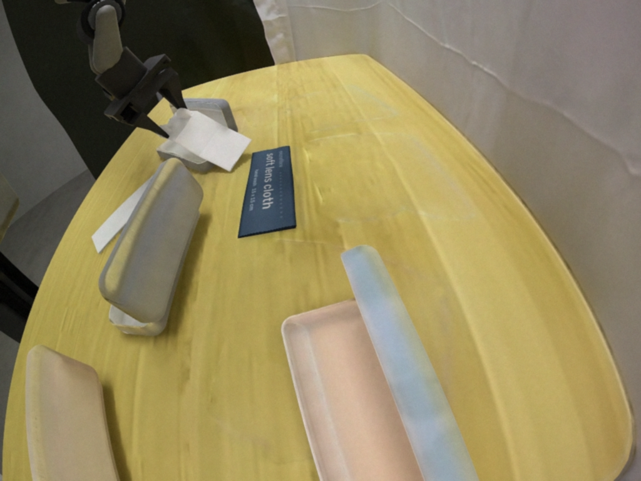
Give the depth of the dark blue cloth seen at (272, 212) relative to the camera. 28.7 centimetres
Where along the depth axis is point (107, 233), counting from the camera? 30.5 centimetres
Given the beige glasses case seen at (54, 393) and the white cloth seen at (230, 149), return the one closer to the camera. The beige glasses case
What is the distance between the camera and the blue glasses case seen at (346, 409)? 16.1 centimetres
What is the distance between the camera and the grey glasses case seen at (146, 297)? 17.9 centimetres
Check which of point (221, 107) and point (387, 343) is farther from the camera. Point (221, 107)
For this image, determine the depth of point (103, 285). 15.2 centimetres
